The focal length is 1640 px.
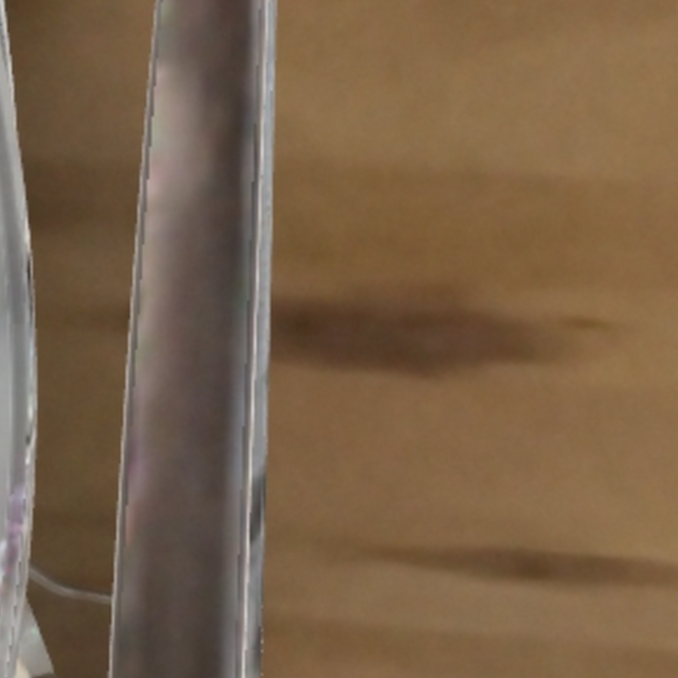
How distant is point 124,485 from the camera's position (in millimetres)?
77

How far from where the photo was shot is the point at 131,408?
0.08 meters

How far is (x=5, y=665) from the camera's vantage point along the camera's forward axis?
0.994ft

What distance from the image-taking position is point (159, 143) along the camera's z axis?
0.08 m

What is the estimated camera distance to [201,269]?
0.08m

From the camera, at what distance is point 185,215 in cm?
8.2
